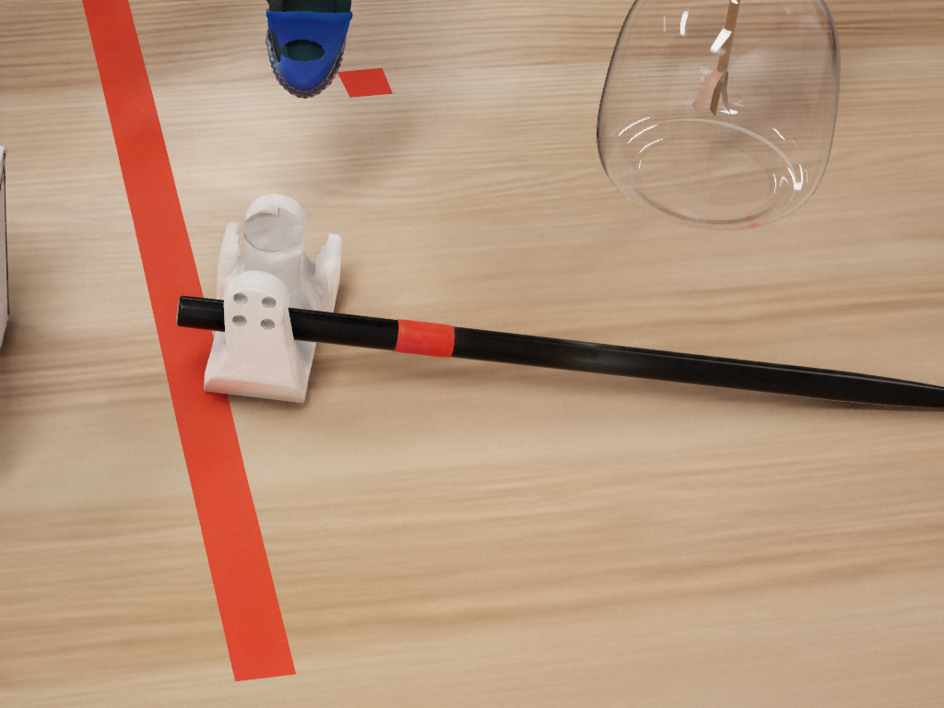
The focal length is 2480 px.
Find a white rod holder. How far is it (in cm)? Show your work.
Location: (277, 221)
Opposite edges: (263, 398), (288, 196)
Size in the image = sqrt((288 - 263)^2 + (398 - 196)^2) = 204 px
Physical size: about 7.3 cm
Distance = focal length * physical size / size in the image = 2480 * 7.3 / 204 = 88.7 cm
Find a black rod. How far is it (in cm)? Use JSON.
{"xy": [430, 341], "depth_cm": 89.1}
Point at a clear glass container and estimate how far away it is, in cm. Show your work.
Location: (725, 111)
Opposite edges: (597, 116), (836, 116)
Size in the image = 836 - 597 = 239 px
Physical size: about 9.6 cm
Distance = focal length * physical size / size in the image = 2480 * 9.6 / 239 = 99.6 cm
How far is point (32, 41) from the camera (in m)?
1.06
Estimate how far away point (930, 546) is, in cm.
87.6
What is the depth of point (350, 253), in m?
0.97
